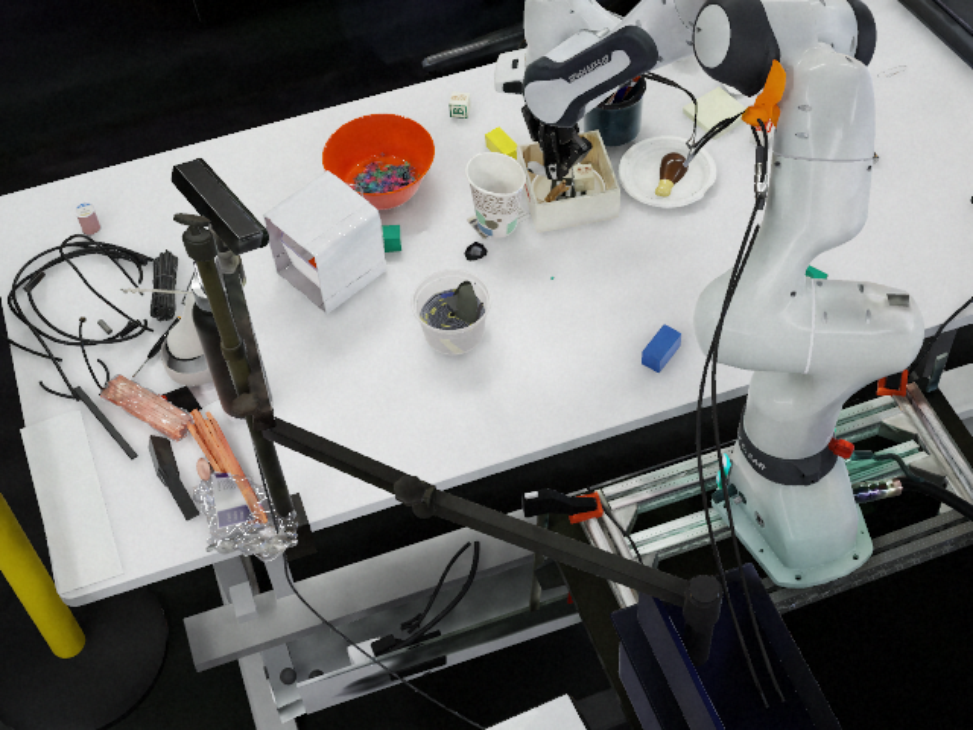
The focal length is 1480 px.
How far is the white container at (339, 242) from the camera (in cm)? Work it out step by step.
Real size ≈ 17.4 cm
Edge pixels: (293, 194), (360, 288)
Apparent size = √((360 - 293)² + (288 - 194)²) = 115 px
Distance from the camera = focal length · real size / apparent size = 1480 · 17.4 / 115 = 223.9 cm
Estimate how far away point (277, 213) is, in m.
2.136
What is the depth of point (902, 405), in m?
2.027
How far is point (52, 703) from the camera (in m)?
2.650
